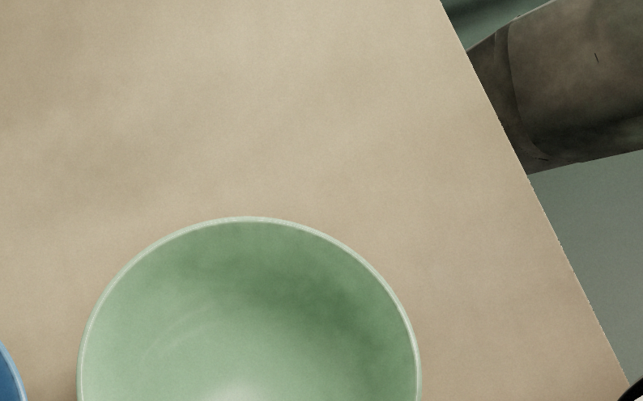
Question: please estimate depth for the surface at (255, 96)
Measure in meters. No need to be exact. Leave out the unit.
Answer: 0.87

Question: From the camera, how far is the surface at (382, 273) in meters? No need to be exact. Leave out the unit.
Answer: 0.84

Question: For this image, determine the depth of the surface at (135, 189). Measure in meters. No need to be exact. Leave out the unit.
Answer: 0.85

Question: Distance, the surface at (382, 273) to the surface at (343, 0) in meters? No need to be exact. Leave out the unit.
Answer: 0.14

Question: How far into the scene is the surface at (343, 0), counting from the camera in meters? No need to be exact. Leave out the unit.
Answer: 0.89

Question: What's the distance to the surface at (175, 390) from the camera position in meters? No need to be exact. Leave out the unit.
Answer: 0.79

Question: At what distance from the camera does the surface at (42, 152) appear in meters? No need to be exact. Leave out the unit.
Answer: 0.85

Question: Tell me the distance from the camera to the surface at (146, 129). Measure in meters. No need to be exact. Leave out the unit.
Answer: 0.86

